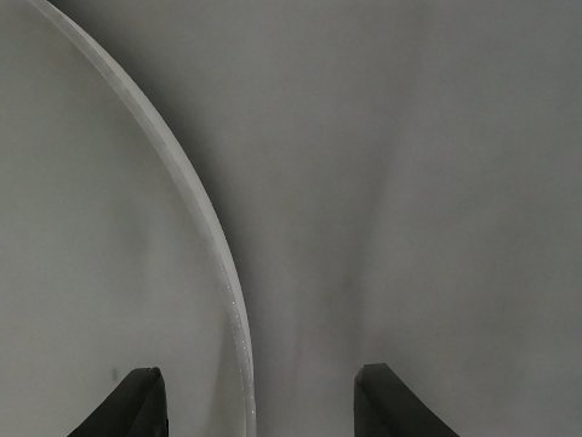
Prompt: Along the viewing direction, how far away is the point at [357, 287] (inches)? A rough figure will do.
Response: 5 inches.

Prompt: Along the viewing direction, how far away is the point at [480, 38] (inches)? A rough figure will do.
Response: 4 inches.

Prompt: Along the viewing direction, how far away is the point at [462, 285] (inches)? A rough figure will do.
Response: 5 inches.

Prompt: Along the viewing direction, how far away is the point at [29, 374] (inches)? A rough figure will do.
Response: 6 inches.

